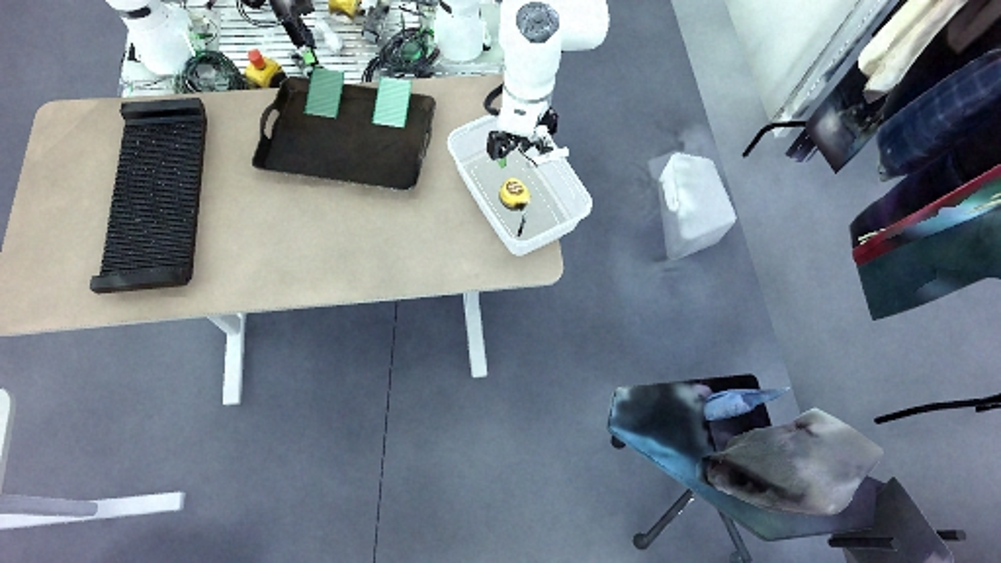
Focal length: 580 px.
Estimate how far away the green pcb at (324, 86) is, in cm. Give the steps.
Physical size: about 11.5 cm
Edges: (320, 114), (328, 70)
Size in the image = sqrt((328 - 320)^2 + (114 - 70)^2) = 45 px
Depth = focal length * physical size / size in the image = 580 * 11.5 / 45 = 148.2 cm
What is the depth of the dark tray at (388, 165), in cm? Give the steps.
Physical size: about 40.0 cm
Edges: (260, 120), (427, 144)
Size in the image = sqrt((427 - 260)^2 + (144 - 120)^2) = 169 px
Depth = focal length * physical size / size in the image = 580 * 40.0 / 169 = 137.3 cm
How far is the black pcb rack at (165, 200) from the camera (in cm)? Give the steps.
Physical size: about 18.9 cm
Edges: (113, 193), (199, 201)
Size in the image = sqrt((199 - 113)^2 + (201 - 193)^2) = 86 px
Depth = focal length * physical size / size in the image = 580 * 18.9 / 86 = 127.5 cm
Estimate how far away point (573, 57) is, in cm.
273.2
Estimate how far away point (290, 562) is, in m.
1.82
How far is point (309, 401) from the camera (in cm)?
202.5
